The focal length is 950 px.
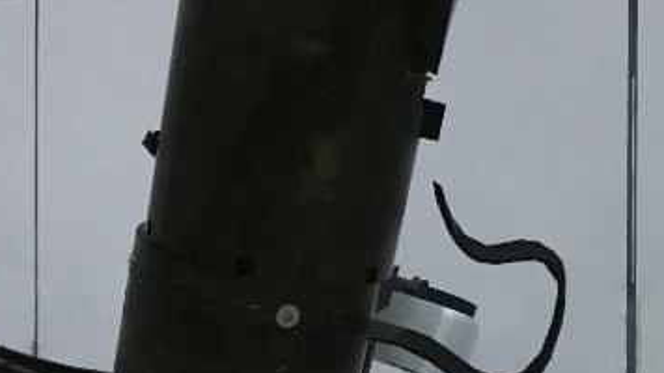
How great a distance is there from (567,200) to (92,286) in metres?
0.323

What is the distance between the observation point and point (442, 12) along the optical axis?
188 mm

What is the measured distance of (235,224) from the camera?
0.188 metres

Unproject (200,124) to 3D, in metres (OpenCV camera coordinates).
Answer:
(-0.026, -0.012, 0.190)

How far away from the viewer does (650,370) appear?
47.4 centimetres

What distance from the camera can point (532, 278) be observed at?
1.653 ft

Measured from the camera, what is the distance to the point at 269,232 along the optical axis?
0.187 m

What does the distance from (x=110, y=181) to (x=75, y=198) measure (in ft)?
0.106

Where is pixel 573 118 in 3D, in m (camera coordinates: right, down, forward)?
(0.127, -0.035, 0.500)

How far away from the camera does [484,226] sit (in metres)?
0.518

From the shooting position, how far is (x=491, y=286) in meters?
0.513

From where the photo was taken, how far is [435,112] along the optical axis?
0.203 metres

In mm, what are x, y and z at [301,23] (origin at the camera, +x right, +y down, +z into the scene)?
(-6, -31, 184)

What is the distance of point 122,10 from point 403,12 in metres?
0.484

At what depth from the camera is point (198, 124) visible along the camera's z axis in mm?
190

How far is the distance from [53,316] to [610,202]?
1.253ft

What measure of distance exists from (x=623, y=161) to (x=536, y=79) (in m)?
0.064
